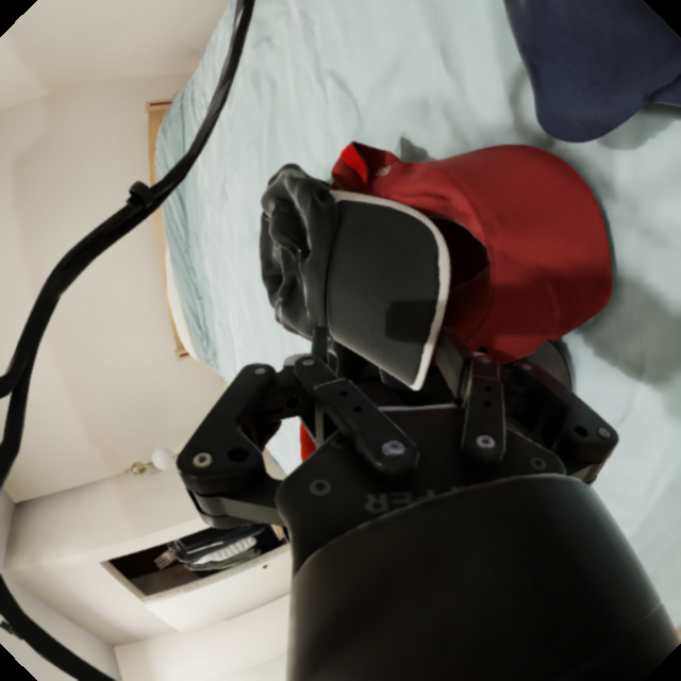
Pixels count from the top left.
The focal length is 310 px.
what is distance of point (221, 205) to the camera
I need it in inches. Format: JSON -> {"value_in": 29.7}
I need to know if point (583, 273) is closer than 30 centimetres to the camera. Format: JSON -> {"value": true}
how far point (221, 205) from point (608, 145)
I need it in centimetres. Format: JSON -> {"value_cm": 84.2}
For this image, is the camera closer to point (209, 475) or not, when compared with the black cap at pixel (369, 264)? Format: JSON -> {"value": true}
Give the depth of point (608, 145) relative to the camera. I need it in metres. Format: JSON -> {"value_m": 0.106}
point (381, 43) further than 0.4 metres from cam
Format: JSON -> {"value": false}
